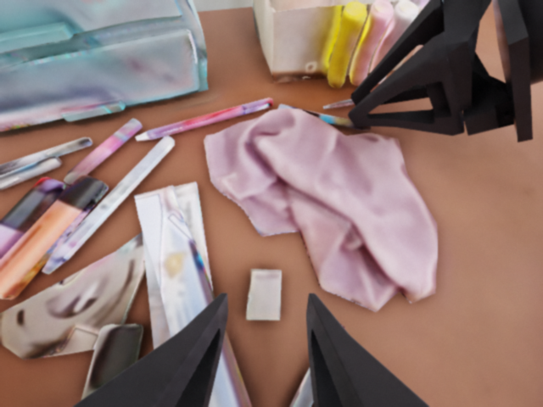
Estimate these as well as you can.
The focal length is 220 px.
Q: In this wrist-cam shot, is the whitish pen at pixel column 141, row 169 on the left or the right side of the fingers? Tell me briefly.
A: Going by the photo, left.
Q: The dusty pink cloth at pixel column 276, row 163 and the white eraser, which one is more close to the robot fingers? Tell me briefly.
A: It's the white eraser that's closer.
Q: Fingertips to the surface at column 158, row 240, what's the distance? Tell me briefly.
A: Around 10.1 centimetres, I'd say.
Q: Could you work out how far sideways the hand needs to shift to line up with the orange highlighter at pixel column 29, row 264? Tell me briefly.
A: Approximately 16.7 centimetres left.
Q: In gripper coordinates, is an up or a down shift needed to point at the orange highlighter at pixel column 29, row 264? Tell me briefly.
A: The gripper should go down.
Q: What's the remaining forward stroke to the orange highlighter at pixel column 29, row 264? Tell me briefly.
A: About 3.8 centimetres along the axis.
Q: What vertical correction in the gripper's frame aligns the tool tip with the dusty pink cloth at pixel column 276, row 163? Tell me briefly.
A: Shift 4.9 centimetres up.
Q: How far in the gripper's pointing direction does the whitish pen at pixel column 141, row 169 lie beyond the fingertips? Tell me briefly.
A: 9.9 centimetres more.
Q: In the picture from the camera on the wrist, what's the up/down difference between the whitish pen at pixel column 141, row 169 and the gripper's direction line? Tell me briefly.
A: Estimate: 4.3 centimetres up.
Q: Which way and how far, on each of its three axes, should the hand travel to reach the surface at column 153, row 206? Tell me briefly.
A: Move 9.4 centimetres left, 1.8 centimetres up and 7.6 centimetres forward.
